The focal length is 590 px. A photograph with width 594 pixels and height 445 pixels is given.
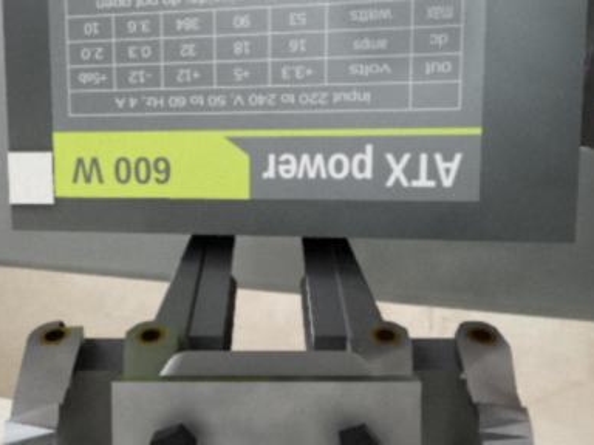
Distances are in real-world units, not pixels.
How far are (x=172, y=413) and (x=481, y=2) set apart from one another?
122 mm

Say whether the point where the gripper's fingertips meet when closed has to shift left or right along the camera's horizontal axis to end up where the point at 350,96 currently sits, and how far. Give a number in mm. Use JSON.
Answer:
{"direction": "right", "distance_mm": 22}

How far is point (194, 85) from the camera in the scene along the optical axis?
0.150 metres

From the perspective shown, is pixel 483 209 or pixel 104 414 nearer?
pixel 104 414

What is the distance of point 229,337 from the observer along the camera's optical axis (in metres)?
0.159

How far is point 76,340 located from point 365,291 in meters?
0.068

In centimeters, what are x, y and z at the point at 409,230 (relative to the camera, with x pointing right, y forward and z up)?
(2.7, 14.6, -0.2)

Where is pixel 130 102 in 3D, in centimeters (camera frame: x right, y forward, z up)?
(-4.3, 15.3, 3.1)

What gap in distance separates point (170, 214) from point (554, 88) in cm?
9.7

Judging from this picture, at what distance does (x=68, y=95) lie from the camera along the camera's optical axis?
0.509 feet

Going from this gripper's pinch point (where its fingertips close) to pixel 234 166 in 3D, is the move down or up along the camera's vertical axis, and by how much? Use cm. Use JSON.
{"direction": "up", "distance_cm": 2.7}

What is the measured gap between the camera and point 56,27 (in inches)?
6.06

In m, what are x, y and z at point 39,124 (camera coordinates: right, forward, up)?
(-0.070, 0.157, 0.027)

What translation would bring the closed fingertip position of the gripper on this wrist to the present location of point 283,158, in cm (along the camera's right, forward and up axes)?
(0.6, -3.4, 2.8)

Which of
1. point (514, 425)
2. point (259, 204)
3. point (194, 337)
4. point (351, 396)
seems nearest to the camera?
point (351, 396)

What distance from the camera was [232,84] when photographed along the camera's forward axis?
14.9 cm

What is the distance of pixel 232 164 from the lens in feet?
0.494

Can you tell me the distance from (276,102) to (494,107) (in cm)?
5.2

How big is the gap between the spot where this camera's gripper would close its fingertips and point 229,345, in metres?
0.034

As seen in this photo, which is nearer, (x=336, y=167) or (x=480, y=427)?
(x=480, y=427)

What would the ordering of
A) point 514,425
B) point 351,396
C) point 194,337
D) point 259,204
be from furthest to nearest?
point 259,204 > point 194,337 > point 514,425 > point 351,396

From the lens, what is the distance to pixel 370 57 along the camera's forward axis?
143 millimetres

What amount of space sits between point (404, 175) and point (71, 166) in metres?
0.087

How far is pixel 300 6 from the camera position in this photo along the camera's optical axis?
0.474ft

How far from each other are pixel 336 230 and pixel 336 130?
0.98 inches

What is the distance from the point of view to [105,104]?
15.4 cm

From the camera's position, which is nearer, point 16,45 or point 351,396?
point 351,396
